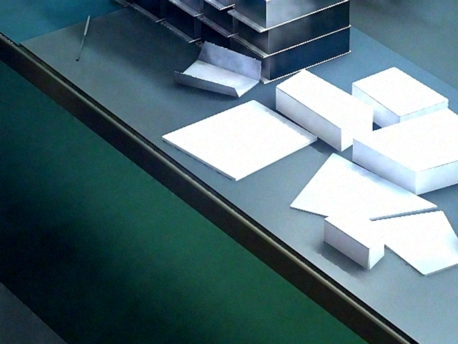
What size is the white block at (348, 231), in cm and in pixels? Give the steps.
Real span ≈ 5.8 cm
Opposite edges: (330, 216), (380, 259)
Apparent span = √((380 − 330)² + (259 − 216)²) = 66 px
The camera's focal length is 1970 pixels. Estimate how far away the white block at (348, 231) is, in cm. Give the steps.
Depth = focal length × real span ÷ apparent span = 1970 × 5.8 ÷ 66 = 173.1 cm
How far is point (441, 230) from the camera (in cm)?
171.1
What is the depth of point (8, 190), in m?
3.145
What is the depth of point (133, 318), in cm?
285.7
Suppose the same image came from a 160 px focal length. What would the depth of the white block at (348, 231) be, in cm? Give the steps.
Depth = focal length × real span ÷ apparent span = 160 × 5.8 ÷ 66 = 14.1 cm
